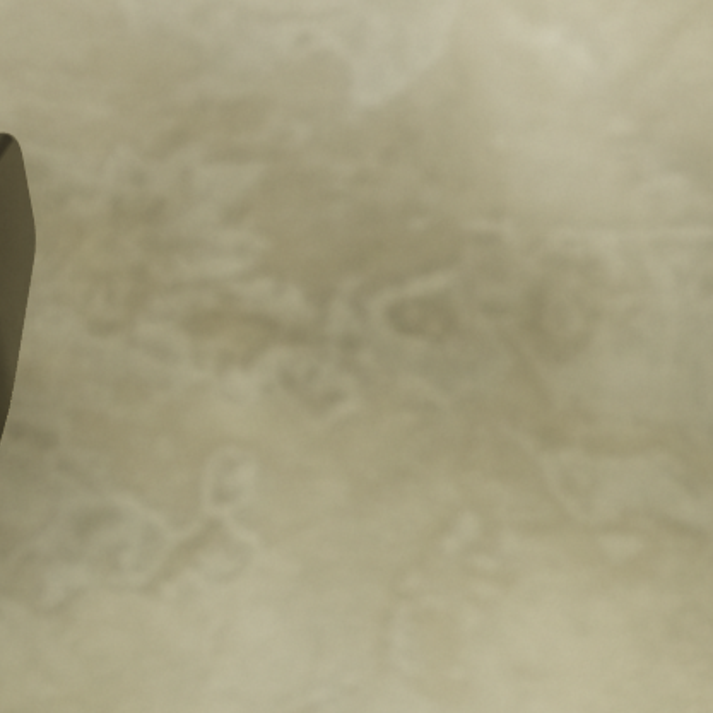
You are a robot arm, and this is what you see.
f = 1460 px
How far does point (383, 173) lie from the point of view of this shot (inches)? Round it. 6 in.
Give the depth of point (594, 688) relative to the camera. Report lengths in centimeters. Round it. 17 cm.
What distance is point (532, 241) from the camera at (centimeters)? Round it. 16 cm.
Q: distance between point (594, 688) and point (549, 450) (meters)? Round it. 0.03 m.
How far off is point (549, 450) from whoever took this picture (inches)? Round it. 6 in.
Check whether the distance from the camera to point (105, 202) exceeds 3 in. Yes.
